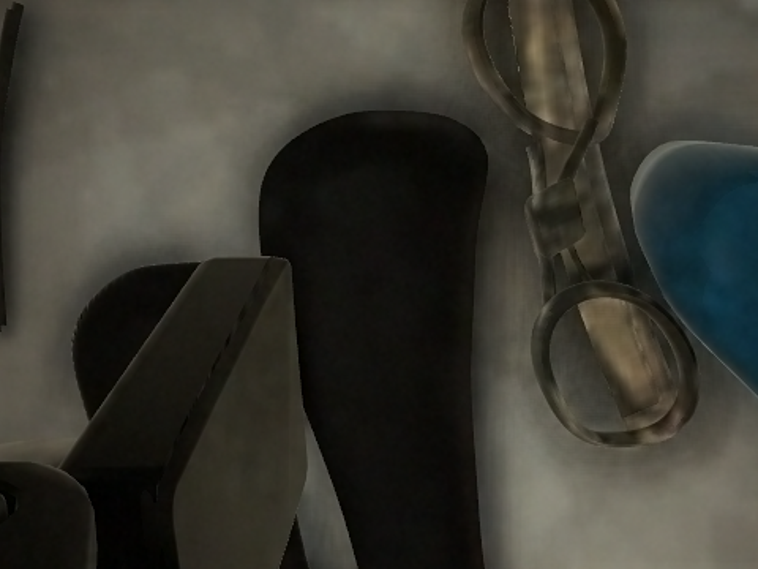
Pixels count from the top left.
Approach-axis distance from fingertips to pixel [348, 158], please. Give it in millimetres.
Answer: roughly 81 millimetres
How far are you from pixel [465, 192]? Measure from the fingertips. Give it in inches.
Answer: roughly 3.1 inches
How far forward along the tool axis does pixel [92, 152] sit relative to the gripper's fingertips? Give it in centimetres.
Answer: roughly 8.9 centimetres
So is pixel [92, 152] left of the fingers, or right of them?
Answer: left
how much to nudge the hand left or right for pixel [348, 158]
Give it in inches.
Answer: left by 1.0 inches
